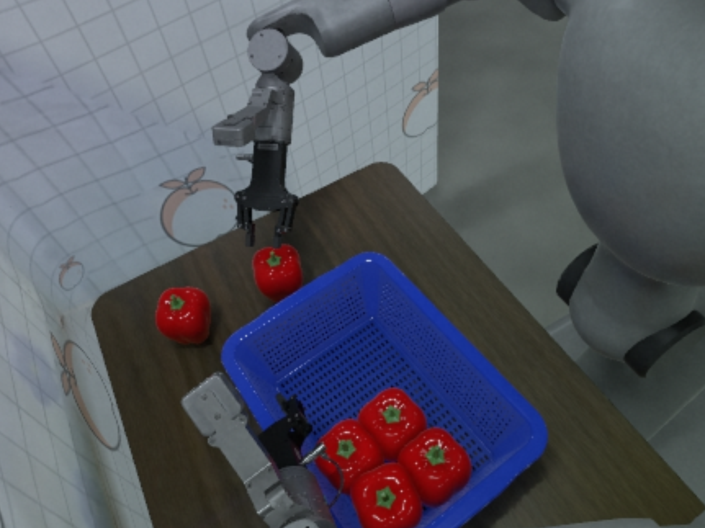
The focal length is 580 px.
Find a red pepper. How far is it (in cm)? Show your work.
Position in the image: (185, 304)
Endpoints: (155, 316), (211, 316)
Size in the image = 211 - 155 = 56 px
True size ≈ 8.1 cm
Distance from the camera = focal length × true size / size in the image = 580 × 8.1 / 56 = 83.9 cm
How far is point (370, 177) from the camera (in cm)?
108.7
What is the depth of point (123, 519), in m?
0.87
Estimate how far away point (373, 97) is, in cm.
145.2
